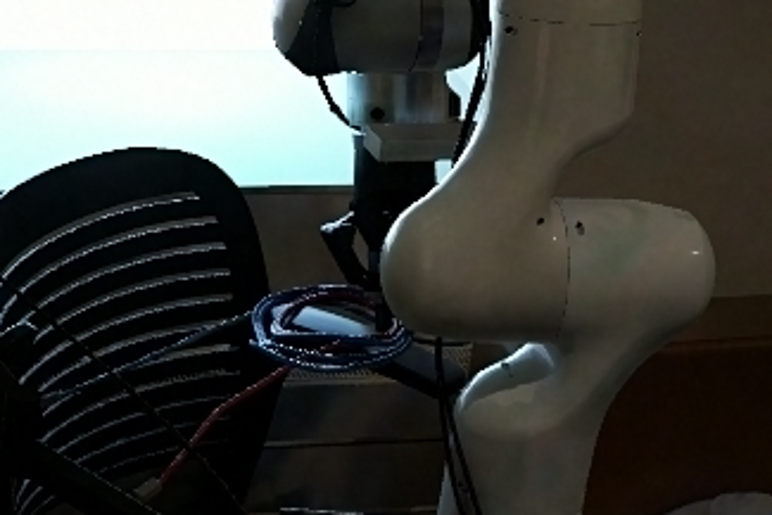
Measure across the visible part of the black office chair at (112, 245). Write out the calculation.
Real span ≈ 18.0 cm
Endpoints: (91, 154), (134, 336)
Span in pixels = √((134 − 91)² + (336 − 154)²) = 187 px
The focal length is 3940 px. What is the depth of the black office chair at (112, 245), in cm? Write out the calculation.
Distance from the camera = focal length × real span / span in pixels = 3940 × 18.0 / 187 = 379.3 cm
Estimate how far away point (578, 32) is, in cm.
286.9
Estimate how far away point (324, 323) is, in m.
3.798
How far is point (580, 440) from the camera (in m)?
2.982
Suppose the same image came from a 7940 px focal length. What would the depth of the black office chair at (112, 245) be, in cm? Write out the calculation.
Distance from the camera = focal length × real span / span in pixels = 7940 × 18.0 / 187 = 764.3 cm
